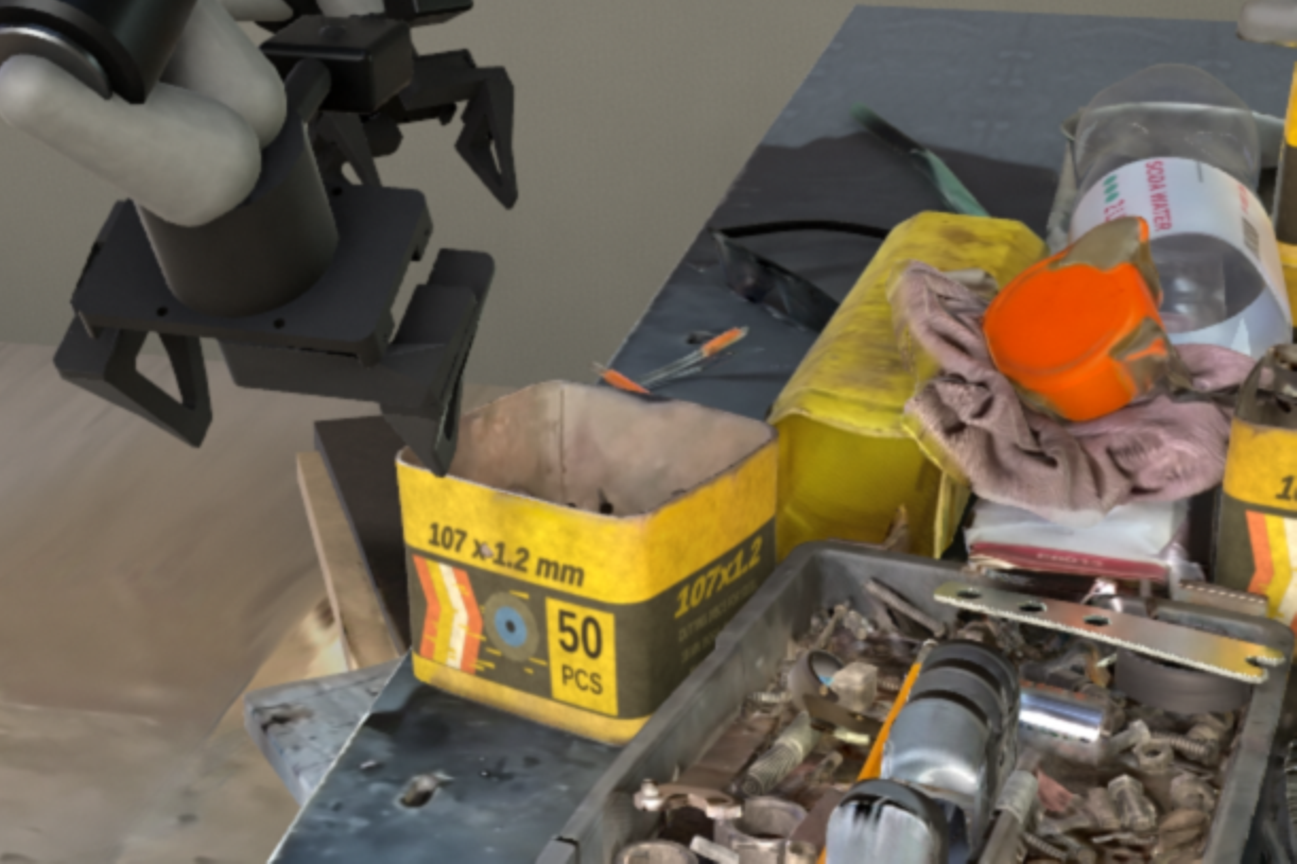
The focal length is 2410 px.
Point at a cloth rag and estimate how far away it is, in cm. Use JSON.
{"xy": [1151, 444], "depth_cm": 112.7}
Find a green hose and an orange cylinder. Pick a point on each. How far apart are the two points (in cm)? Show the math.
Green hose: at (865, 117), depth: about 196.5 cm
Orange cylinder: at (1068, 306), depth: about 116.0 cm
Difference in the image plane: about 17.3 cm
Depth difference = 196.5 - 116.0 = 80.5 cm
Total distance = sqrt(difference in the image plane^2 + depth difference^2) = sqrt(17.3^2 + 80.5^2) = 82.3 cm
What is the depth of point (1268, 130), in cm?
155.4
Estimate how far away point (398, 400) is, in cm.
74.9
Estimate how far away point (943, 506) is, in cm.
112.2
